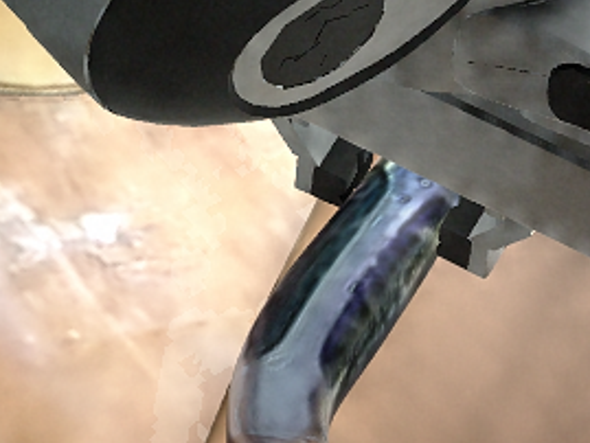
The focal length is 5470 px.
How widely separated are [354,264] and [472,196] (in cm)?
4.6

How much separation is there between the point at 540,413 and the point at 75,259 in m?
0.136

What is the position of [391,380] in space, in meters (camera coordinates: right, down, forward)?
(0.027, 0.044, 1.510)

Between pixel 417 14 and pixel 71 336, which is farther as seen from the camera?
pixel 71 336

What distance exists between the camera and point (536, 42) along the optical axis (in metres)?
1.285

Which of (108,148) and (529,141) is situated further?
(108,148)

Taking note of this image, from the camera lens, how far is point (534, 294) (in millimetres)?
1528

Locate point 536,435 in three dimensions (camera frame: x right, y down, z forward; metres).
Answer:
(0.066, 0.059, 1.504)

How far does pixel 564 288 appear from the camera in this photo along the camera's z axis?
1.530 meters

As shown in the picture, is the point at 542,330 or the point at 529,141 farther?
the point at 542,330

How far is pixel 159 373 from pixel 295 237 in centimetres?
5.9

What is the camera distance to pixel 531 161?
1.357 meters

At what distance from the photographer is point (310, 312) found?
1.403 m

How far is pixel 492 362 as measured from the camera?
1.515 m

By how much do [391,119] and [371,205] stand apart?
5.8 centimetres

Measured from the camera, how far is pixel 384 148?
1.383 m

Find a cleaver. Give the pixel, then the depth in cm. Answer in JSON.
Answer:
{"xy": [303, 354], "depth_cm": 139.7}

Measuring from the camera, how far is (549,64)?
1.292 m
